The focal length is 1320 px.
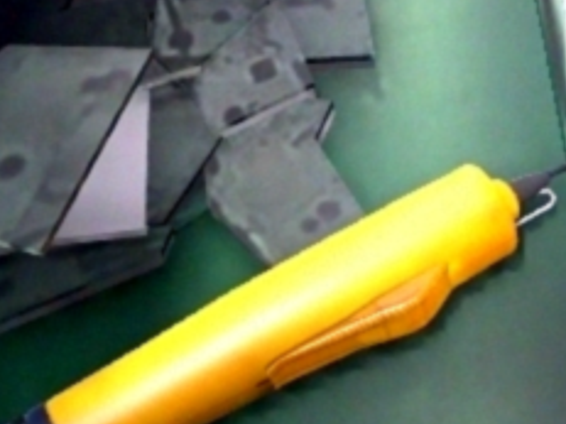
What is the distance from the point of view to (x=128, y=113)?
0.548 meters

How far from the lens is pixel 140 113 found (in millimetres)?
547

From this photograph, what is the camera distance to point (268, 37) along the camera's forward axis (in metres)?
0.555

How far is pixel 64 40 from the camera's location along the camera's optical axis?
0.575 m

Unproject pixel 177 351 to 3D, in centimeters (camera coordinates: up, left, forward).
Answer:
(-4.5, 3.4, 43.8)

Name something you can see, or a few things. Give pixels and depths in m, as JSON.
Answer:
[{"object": "orange electric screwdriver", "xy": [300, 300], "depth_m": 0.440}, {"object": "grey polygonal slab", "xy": [55, 106], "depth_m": 0.418}]

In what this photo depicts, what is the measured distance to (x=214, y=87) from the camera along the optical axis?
1.780ft

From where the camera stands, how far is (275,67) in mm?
542

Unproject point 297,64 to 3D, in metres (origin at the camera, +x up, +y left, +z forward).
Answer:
(0.060, -0.006, 0.540)

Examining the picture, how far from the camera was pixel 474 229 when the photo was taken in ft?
1.466

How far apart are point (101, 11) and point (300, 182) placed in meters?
0.136

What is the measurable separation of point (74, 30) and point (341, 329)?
0.691 feet

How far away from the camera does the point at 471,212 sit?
44.8cm
